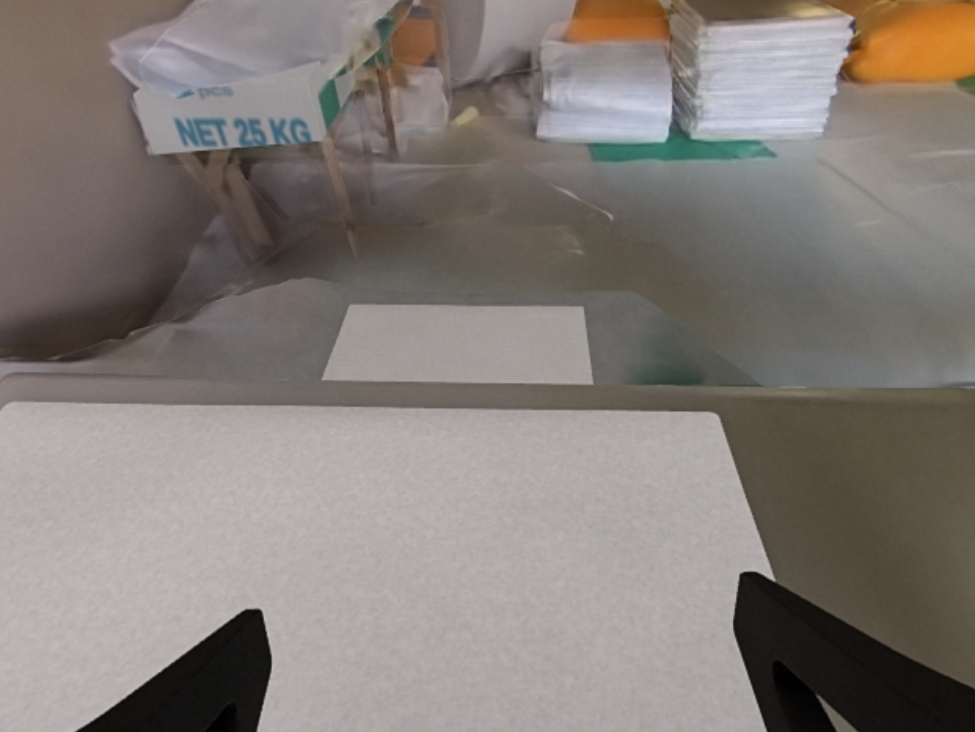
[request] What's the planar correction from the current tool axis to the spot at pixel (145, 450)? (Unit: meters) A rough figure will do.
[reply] 0.19 meters to the left, 0.08 meters down.
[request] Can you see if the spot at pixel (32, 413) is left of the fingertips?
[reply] Yes.
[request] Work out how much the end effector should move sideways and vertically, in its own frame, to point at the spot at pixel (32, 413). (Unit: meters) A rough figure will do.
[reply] 0.28 meters to the left, 0.07 meters down.
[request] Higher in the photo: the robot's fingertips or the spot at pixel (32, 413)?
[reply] The spot at pixel (32, 413).
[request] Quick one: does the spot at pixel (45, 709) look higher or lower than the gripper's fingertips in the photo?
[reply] Lower.
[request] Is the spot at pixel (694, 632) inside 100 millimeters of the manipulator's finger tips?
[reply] No.
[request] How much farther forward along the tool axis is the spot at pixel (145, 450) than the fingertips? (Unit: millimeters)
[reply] 207 millimeters.
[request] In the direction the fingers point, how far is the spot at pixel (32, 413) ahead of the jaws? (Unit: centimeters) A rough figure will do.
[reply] 24 centimeters.
